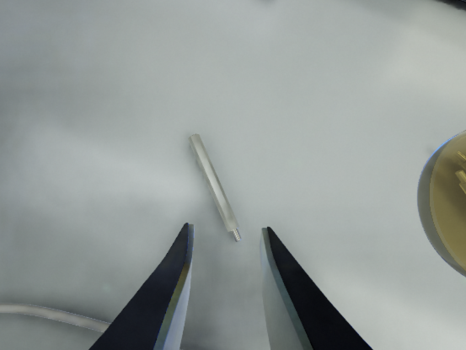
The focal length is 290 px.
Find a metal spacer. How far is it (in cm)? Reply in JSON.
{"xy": [216, 192], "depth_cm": 12.3}
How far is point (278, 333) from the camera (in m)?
0.072
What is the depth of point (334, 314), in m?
0.063
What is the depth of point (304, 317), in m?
0.062
